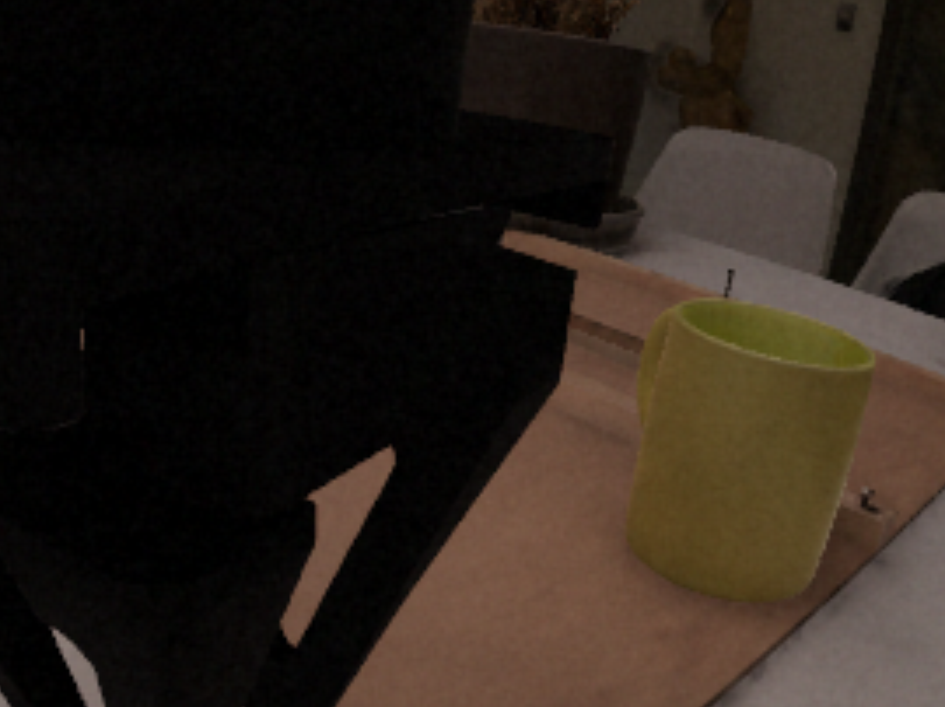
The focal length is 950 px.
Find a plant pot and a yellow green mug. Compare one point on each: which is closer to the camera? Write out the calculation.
Plant pot: pixel (526, 71), depth: about 80.2 cm
Yellow green mug: pixel (743, 439), depth: about 31.5 cm
Compare the depths: 31.5 < 80.2
Closer to the camera: yellow green mug
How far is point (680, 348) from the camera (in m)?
0.326
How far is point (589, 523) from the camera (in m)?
0.383
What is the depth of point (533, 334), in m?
0.119
